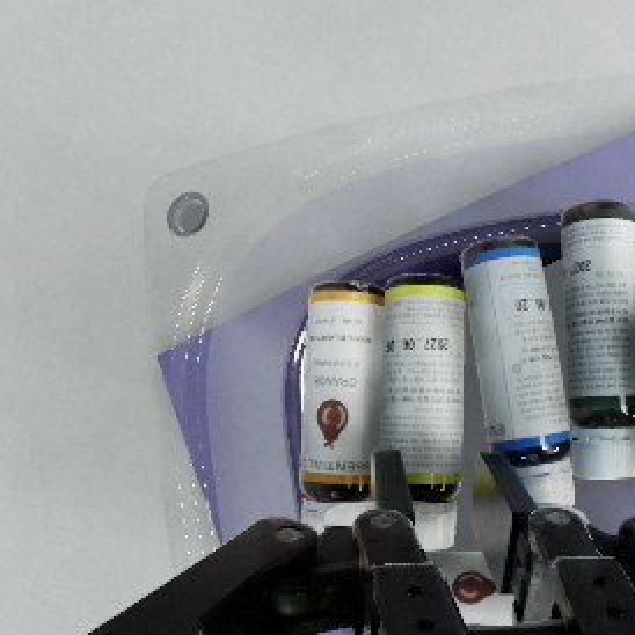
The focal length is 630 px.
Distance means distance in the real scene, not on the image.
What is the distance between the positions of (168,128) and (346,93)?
7.6 cm

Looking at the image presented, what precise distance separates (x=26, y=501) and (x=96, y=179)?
0.457 ft

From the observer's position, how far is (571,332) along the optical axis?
166 millimetres

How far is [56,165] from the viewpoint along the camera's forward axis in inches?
10.48

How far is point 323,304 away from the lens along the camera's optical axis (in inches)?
7.25

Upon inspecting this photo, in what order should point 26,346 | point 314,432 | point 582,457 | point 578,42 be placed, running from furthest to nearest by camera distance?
point 26,346 → point 578,42 → point 314,432 → point 582,457

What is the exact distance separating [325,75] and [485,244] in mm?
103

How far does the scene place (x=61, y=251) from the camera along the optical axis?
0.840 ft

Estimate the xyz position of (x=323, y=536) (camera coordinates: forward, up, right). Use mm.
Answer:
(123, -44, 1)

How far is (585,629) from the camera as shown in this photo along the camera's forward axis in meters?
0.077

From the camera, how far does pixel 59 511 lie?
23.6cm

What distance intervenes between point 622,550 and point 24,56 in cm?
33.6

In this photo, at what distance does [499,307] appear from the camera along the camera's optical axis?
16.7cm

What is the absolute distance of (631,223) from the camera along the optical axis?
16.2 centimetres

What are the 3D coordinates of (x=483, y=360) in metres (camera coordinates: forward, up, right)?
(0.171, -0.012, 0.046)

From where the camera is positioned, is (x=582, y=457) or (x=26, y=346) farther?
(x=26, y=346)

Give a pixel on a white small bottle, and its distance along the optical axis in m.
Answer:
(418, 304), 0.174 m
